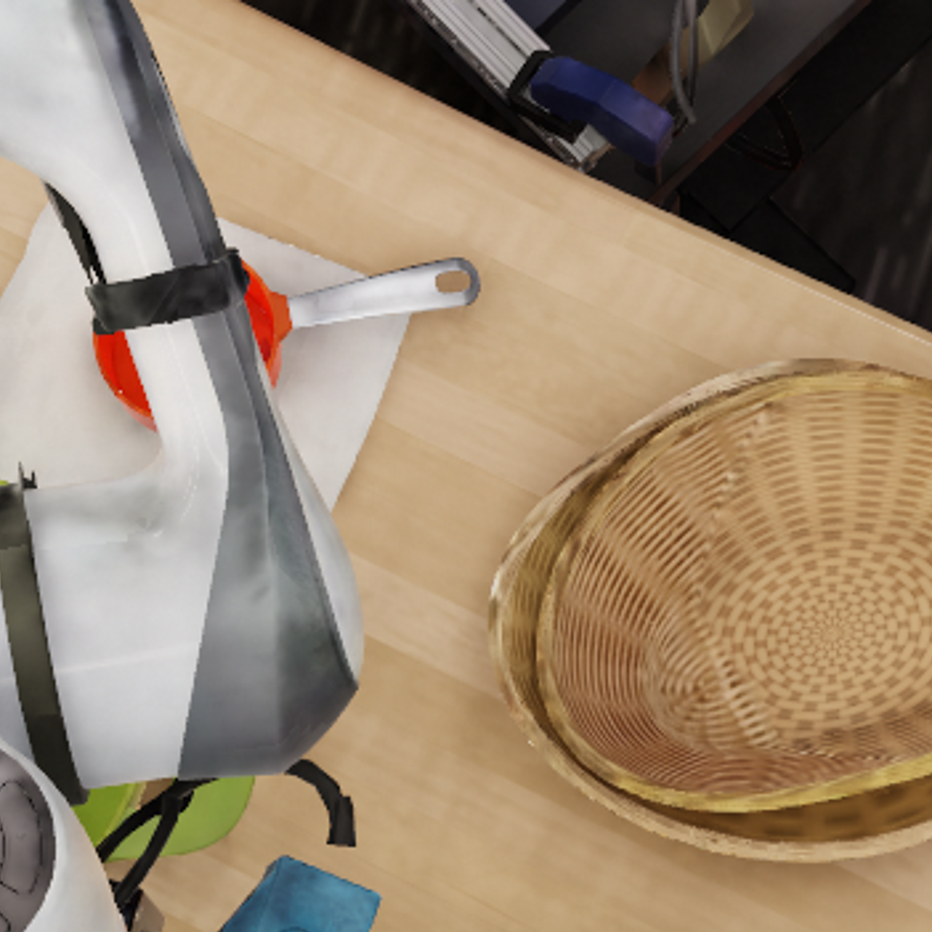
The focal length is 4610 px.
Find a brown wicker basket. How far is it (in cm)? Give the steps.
Pixel: (781, 505)
Opposite edges: (770, 382), (872, 791)
Apparent size = sqrt((872 - 770)^2 + (791 - 382)^2) = 422 px
Actual size ≈ 16.4 cm
Depth = focal length * actual size / apparent size = 4610 * 16.4 / 422 = 179.2 cm
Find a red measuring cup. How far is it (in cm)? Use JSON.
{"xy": [317, 309], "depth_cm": 179.3}
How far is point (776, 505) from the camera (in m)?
1.781
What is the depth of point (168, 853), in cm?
169.9
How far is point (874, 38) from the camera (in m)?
2.757
